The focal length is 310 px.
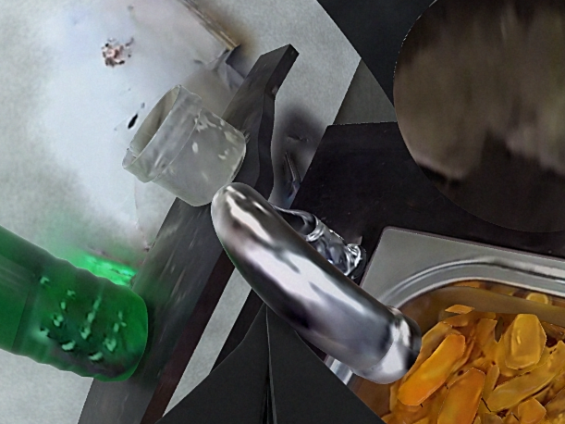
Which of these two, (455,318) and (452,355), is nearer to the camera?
(452,355)

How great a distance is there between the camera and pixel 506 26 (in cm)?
11.3

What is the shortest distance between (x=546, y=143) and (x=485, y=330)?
21.7 cm

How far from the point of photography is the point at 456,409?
23.5 cm

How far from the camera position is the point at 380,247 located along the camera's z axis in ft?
1.008

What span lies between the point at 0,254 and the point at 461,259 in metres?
0.375

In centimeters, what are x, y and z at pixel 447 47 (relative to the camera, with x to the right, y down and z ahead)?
(10.2, -9.8, 14.8)

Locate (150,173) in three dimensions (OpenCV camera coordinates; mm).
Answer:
(-101, -29, 216)

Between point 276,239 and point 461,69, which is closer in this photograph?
point 276,239

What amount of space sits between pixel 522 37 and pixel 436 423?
1.244 ft

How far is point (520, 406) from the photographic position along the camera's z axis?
17.7cm

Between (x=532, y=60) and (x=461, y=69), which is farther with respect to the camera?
(x=461, y=69)

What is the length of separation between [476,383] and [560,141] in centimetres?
24.2

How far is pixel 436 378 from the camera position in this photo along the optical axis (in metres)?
0.282

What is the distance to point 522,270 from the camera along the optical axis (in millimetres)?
206

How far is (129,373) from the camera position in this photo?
0.207 meters

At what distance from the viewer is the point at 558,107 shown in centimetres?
12.2

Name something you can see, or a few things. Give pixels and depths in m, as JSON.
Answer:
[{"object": "translucent plastic container", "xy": [160, 149], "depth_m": 0.206}, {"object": "round board", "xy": [547, 92], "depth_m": 0.121}, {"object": "green plastic bottle", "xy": [94, 322], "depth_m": 0.187}, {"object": "fruit slice", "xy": [426, 381], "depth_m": 0.288}]
